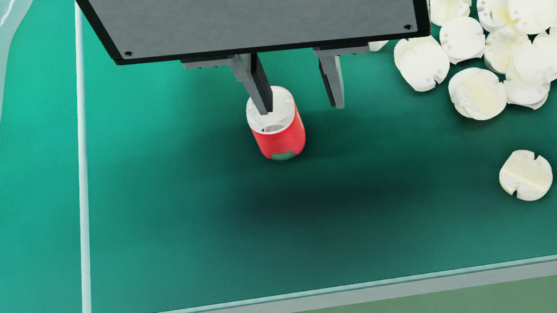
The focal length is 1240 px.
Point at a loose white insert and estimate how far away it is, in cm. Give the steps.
Location: (424, 69)
Endpoints: (405, 79), (444, 52)
Span in the image = √((444 - 405)² + (79 - 52)²) = 47 px
True span ≈ 2.8 cm
Distance from the camera = focal length · true span / span in the image = 1240 · 2.8 / 47 = 73.9 cm
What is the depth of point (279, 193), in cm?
70.3
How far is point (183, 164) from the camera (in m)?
0.72
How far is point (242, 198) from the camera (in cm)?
70.6
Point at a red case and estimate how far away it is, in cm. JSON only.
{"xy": [280, 147], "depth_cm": 69.6}
